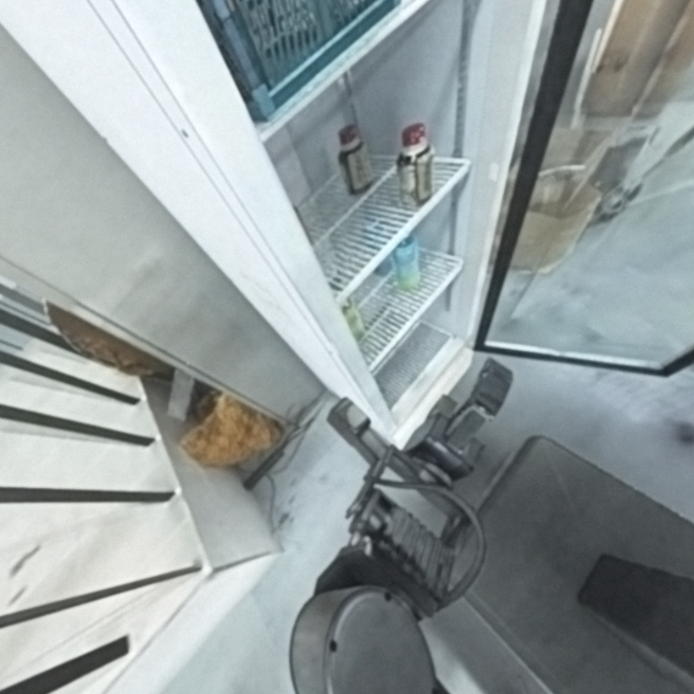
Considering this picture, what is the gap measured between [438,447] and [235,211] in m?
0.324

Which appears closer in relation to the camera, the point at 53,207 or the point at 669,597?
the point at 53,207

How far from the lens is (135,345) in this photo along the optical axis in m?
0.632

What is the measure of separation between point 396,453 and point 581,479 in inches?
36.50

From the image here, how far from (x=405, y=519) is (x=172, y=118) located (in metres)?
0.402

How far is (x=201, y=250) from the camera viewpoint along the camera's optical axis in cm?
64.9

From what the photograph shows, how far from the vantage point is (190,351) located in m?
0.771

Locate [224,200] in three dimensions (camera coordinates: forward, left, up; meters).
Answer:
(0.233, 0.128, 0.149)

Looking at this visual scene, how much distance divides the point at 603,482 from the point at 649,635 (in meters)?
0.416

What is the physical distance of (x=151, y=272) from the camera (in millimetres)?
582

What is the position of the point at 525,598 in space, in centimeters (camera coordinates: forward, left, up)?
(81.1, -46.0, -67.8)

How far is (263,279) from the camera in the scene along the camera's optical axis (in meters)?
0.394

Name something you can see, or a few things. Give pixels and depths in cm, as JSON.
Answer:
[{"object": "teal basket", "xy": [288, 72], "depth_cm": 27.6}, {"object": "blue bottle", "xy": [408, 278], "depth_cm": 75.5}]

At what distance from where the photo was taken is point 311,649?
188 millimetres

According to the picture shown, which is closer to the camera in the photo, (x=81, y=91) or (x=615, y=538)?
(x=81, y=91)

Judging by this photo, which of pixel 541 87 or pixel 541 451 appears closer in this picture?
pixel 541 87

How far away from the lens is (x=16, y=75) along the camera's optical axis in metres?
0.313

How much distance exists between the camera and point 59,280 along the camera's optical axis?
0.458 metres
